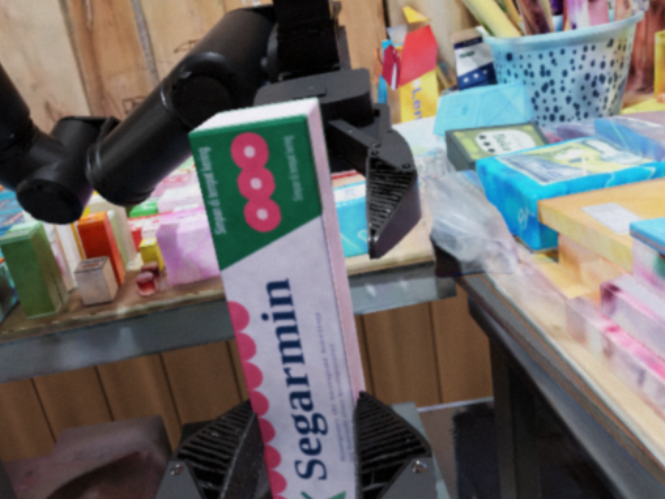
Query: I'd like the distance from the camera to the blue basket at (562, 93). I need it in centimeters.
Result: 97
Query: From this vantage point, how far off is the point at (126, 120) in centimeters?
Result: 54
Query: distance camera the point at (285, 461)
I need it in centimeters.
Result: 25
Query: Camera distance of the point at (468, 144) in centimeters?
Result: 87
Query: How far is the point at (344, 60) from where the picture was taken in centimeters?
Result: 47
Query: Which is further into the scene, the point at (272, 359) or the point at (33, 261)?
Result: point at (33, 261)
Query: Please report the distance between the lens and the point at (619, 231). I need it in centimeters.
Result: 57
